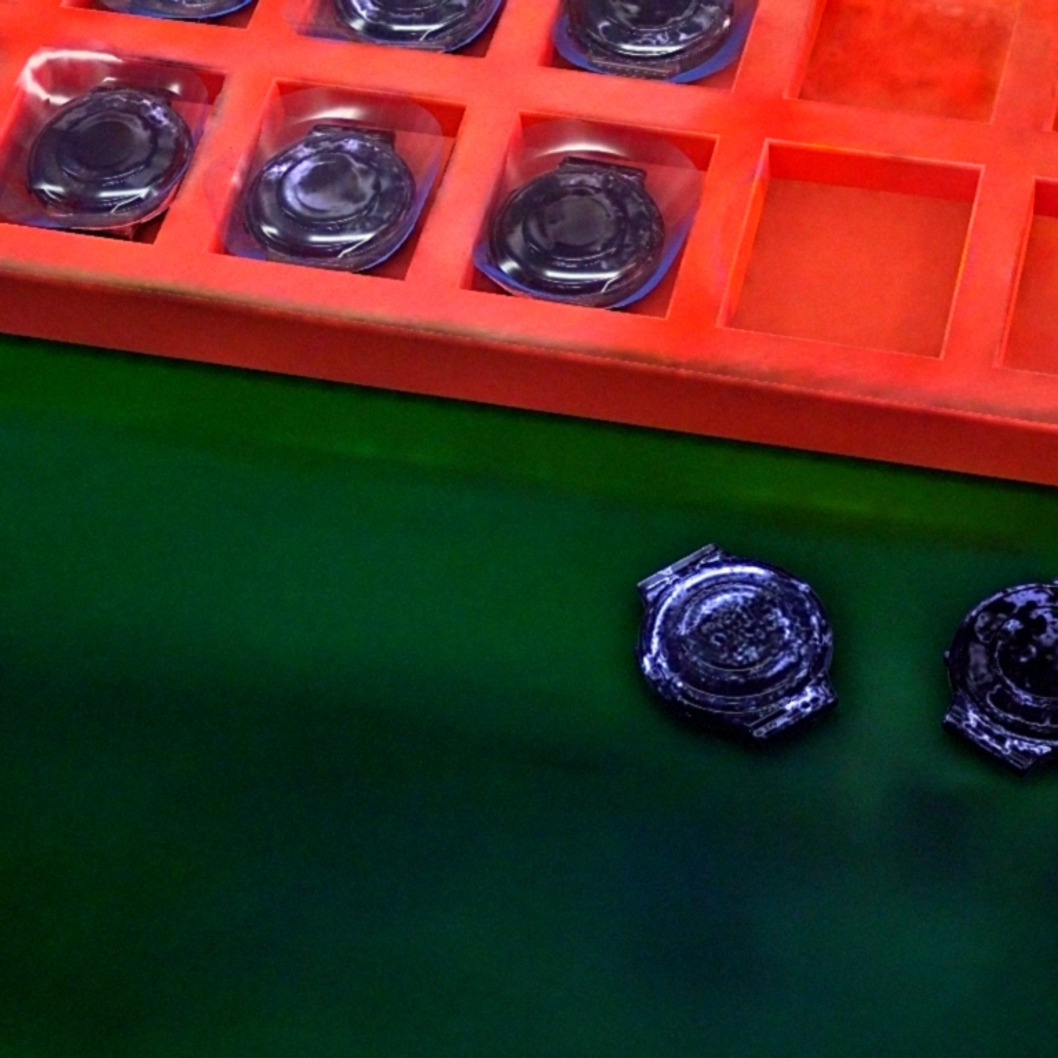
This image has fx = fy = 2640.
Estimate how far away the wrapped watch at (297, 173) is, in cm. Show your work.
Actual size ≈ 6.1 cm
Opposite edges: (213, 161), (428, 192)
Apparent size = √((428 - 213)² + (192 - 161)²) = 217 px
Distance from the camera = focal length · actual size / apparent size = 2640 · 6.1 / 217 = 74.2 cm
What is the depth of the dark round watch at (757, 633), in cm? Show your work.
Actual size ≈ 4.8 cm
Opposite edges: (653, 691), (820, 600)
Apparent size = √((820 - 653)² + (691 - 600)²) = 190 px
Distance from the camera = focal length · actual size / apparent size = 2640 · 4.8 / 190 = 66.7 cm
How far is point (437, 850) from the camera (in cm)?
63.1
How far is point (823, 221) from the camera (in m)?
0.718
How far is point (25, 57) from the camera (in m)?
0.759
